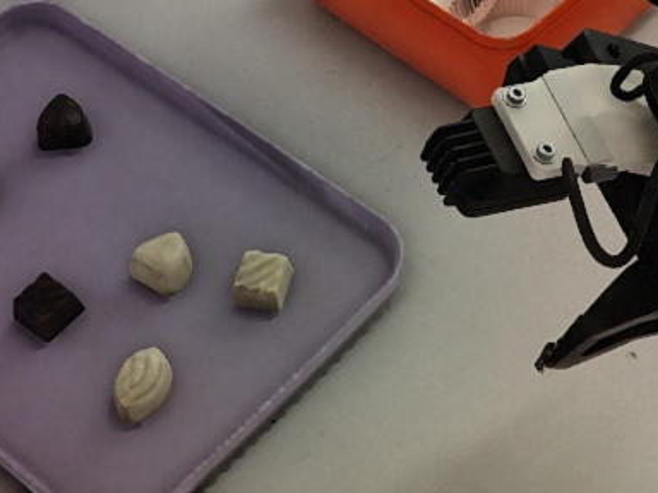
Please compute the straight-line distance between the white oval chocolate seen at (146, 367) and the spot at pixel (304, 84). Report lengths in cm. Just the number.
21
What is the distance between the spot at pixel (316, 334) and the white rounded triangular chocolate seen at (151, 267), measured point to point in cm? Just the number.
9
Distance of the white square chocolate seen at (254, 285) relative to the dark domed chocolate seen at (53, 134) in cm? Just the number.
16
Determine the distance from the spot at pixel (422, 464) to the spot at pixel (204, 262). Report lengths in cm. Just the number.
16
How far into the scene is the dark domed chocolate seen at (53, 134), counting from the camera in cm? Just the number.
94
